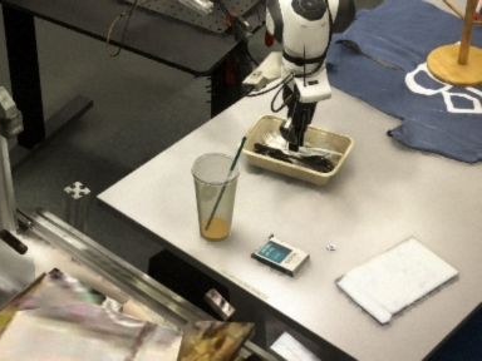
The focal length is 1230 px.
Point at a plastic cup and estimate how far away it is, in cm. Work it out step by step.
Position in the image: (219, 213)
Edge pixels: (197, 210), (233, 210)
Apparent size = 233 - 197 = 36 px
True size: about 7.0 cm
Depth = focal length * true size / apparent size = 1230 * 7.0 / 36 = 239.2 cm
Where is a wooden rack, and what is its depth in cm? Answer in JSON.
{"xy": [452, 60], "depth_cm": 290.2}
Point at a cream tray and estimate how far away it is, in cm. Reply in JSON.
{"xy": [267, 123], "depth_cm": 269.8}
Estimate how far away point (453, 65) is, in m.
2.89
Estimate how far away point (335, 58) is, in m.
2.92
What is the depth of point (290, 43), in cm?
240.4
